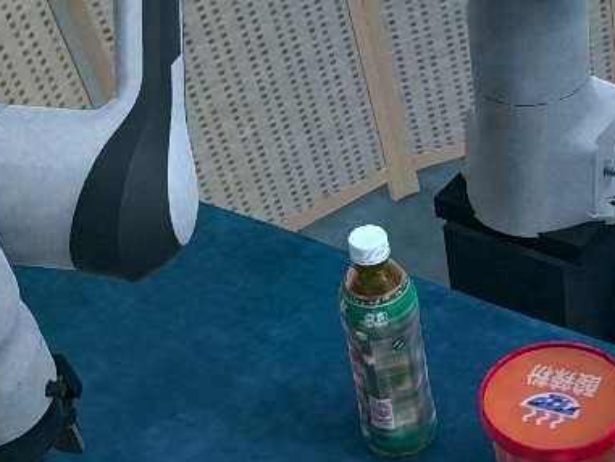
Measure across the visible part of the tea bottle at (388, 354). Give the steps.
True size ≈ 6.0 cm
Opposite edges: (350, 361), (424, 349)
Size in pixels = √((424 − 350)² + (361 − 349)²) = 75 px
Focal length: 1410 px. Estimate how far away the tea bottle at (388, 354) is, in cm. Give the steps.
Distance = focal length × true size / size in pixels = 1410 × 6.0 / 75 = 112.8 cm
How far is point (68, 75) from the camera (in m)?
2.152
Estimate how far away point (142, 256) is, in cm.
82.1
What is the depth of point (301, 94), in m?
2.486
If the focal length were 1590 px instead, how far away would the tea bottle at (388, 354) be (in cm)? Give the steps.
Distance = focal length × true size / size in pixels = 1590 × 6.0 / 75 = 127.2 cm
